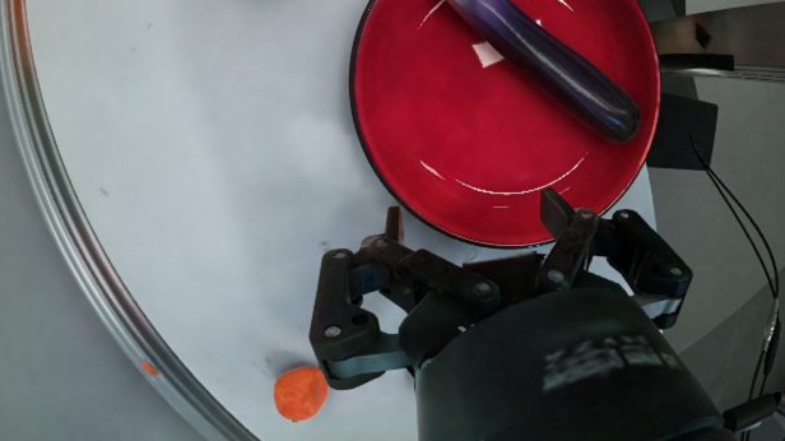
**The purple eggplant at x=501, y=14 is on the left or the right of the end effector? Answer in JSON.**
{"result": "right"}

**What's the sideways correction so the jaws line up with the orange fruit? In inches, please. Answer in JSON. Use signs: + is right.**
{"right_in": -6.0}

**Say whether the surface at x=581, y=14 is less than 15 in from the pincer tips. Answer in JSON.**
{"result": true}

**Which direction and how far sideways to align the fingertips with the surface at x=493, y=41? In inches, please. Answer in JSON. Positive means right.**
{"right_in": 0.9}

